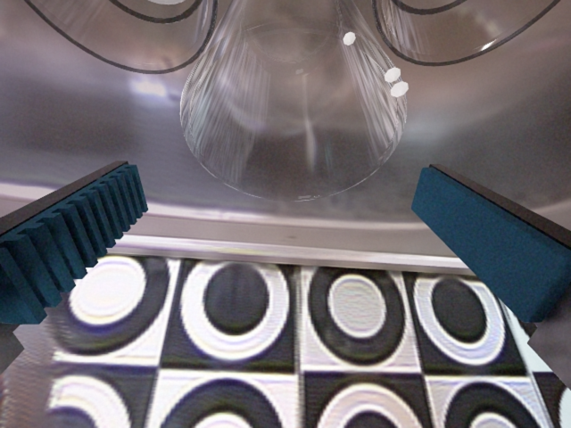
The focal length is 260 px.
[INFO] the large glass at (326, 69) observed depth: 0.134 m
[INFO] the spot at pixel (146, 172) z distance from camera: 0.165 m
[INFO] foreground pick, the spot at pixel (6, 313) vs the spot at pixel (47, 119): the spot at pixel (6, 313)
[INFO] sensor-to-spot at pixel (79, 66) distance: 0.151 m
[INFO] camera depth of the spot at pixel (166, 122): 0.173 m
